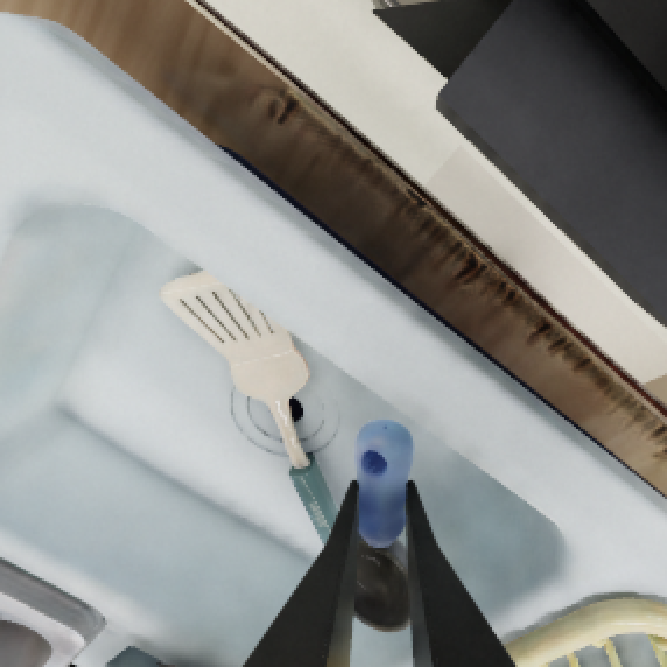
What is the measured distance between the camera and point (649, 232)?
0.322ft

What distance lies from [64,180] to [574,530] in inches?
6.87

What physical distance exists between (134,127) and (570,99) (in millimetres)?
115

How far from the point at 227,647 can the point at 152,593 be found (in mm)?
44

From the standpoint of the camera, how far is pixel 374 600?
0.170 metres

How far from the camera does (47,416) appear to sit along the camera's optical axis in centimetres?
23.2

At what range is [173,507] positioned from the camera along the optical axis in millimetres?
243

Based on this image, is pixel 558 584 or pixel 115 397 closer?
pixel 558 584

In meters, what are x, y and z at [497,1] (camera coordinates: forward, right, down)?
(0.123, 0.069, -0.139)

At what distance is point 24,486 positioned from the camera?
0.214m

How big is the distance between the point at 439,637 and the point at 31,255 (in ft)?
0.501

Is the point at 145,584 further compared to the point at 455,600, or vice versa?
the point at 145,584

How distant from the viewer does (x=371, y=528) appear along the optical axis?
0.463ft

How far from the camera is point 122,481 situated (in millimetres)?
238

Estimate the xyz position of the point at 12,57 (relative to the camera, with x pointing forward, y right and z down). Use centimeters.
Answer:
(8.5, -6.8, -6.3)

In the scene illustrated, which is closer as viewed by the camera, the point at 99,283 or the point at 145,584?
the point at 99,283

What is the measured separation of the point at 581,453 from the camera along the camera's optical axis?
0.100 meters
